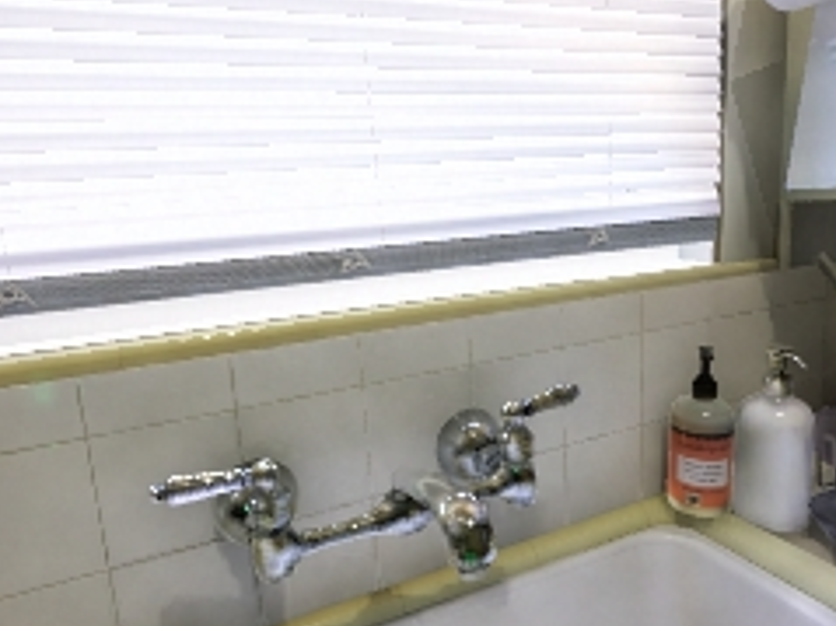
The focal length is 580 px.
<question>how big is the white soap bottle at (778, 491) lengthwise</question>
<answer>around 14.5 centimetres</answer>
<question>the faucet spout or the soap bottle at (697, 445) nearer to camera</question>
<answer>the faucet spout</answer>
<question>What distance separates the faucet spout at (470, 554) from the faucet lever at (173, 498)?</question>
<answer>around 20.7 centimetres</answer>
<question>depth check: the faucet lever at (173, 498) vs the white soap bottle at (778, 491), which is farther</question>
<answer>the white soap bottle</answer>
